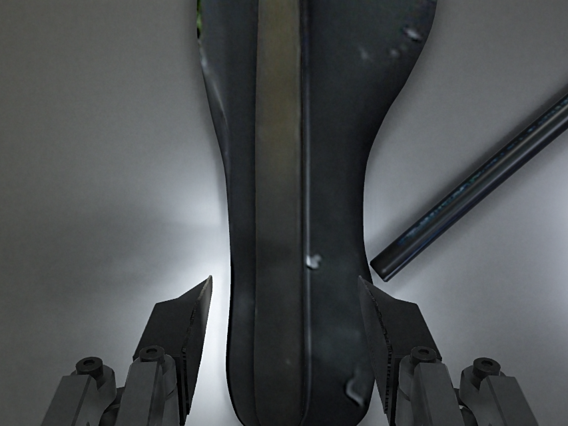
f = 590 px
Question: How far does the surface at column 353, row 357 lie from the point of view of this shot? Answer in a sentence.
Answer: That's 23 centimeters.

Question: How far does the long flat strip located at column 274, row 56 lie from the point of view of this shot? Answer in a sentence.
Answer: That's 22 centimeters.

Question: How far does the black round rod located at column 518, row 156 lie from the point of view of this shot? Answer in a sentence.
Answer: That's 22 centimeters.

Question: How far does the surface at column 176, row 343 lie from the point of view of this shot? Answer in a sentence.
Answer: That's 14 centimeters.

